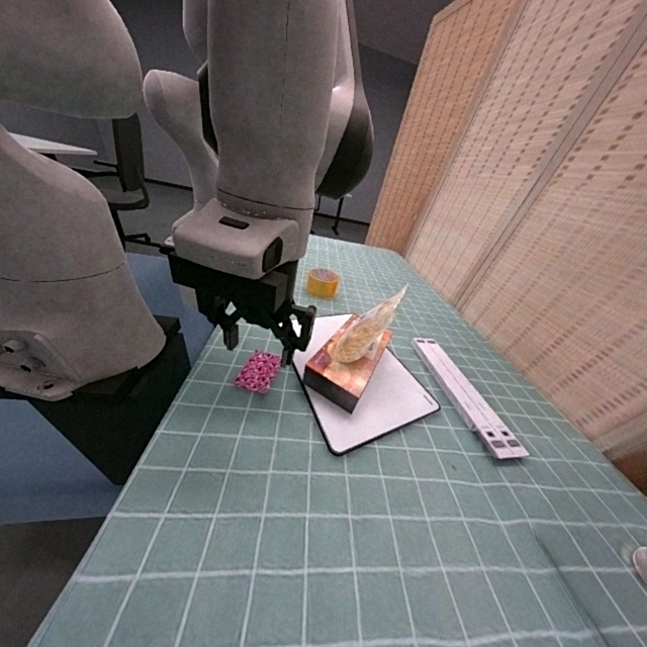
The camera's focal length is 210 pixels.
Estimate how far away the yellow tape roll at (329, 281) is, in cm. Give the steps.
Actual span ≈ 8.9 cm
Opposite edges: (307, 279), (337, 287)
Span in pixels = √((337 − 307)² + (287 − 279)²) = 31 px
Depth = focal length × actual span ÷ span in pixels = 210 × 8.9 ÷ 31 = 60.3 cm
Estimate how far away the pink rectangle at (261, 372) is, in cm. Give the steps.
Actual span ≈ 5.7 cm
Opposite edges: (245, 364), (273, 378)
Span in pixels = √((273 − 245)² + (378 − 364)²) = 31 px
Depth = focal length × actual span ÷ span in pixels = 210 × 5.7 ÷ 31 = 38.6 cm
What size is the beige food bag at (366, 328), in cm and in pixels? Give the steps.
Actual span ≈ 16.8 cm
Opposite edges: (338, 360), (403, 287)
Span in pixels = √((403 − 338)² + (360 − 287)²) = 98 px
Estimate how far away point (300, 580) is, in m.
0.194
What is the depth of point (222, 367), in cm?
36.3
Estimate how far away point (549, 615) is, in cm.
20.8
